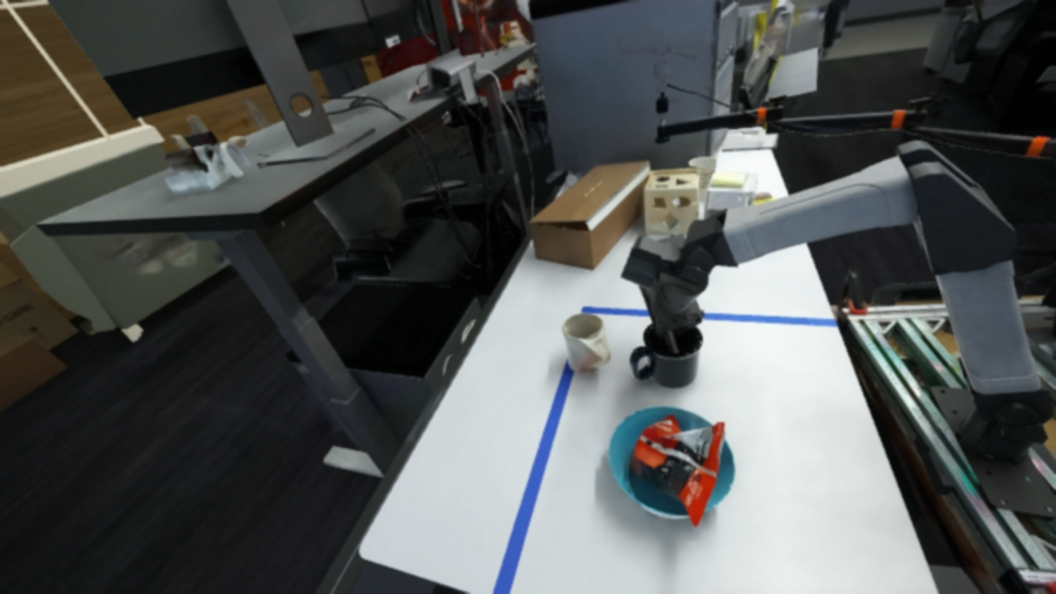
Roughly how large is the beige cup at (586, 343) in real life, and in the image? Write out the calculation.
True size ≈ 12.1 cm
Opposite edges: (581, 313), (592, 372)
Size in the image = √((592 - 581)² + (372 - 313)²) = 60 px
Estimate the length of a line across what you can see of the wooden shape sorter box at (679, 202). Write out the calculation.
True size ≈ 14.4 cm
Opposite edges: (645, 202), (699, 202)
Size in the image = 699 - 645 = 54 px
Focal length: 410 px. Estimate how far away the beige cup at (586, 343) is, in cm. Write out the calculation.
Distance = focal length × true size / size in the image = 410 × 12.1 / 60 = 82.7 cm
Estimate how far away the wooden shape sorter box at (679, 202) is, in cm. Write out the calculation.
Distance = focal length × true size / size in the image = 410 × 14.4 / 54 = 109.3 cm
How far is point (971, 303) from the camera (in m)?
0.463
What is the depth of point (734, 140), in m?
1.660
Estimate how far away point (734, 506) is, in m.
0.598
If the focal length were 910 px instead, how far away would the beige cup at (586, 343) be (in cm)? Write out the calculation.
Distance = focal length × true size / size in the image = 910 × 12.1 / 60 = 183.5 cm
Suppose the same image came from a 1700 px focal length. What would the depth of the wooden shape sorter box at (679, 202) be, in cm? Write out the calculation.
Distance = focal length × true size / size in the image = 1700 × 14.4 / 54 = 453.3 cm
